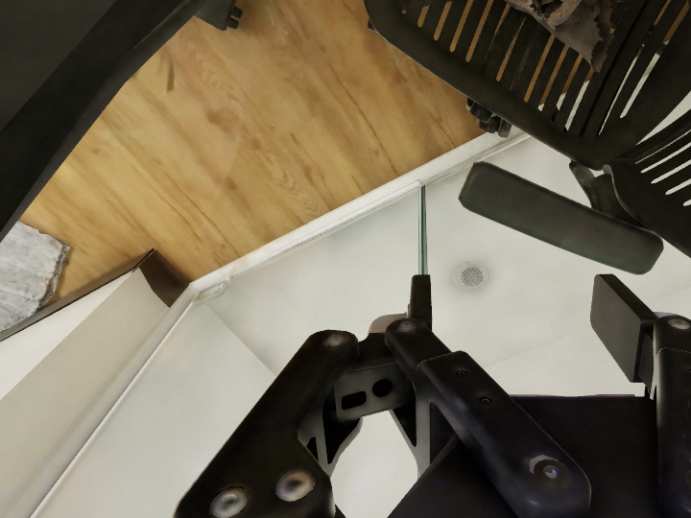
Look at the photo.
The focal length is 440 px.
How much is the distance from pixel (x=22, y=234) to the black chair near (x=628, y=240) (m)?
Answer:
It comes to 1.542 m.
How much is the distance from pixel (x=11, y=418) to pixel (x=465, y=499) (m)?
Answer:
It comes to 1.111 m.
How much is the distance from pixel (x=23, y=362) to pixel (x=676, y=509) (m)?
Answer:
It comes to 1.300 m.
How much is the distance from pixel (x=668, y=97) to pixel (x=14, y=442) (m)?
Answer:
It comes to 1.248 m.
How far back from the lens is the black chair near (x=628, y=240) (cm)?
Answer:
Roughly 41.2 cm from the viewpoint.
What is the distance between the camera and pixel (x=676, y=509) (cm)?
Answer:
Pixel (x=676, y=509) sits about 5.8 cm away.
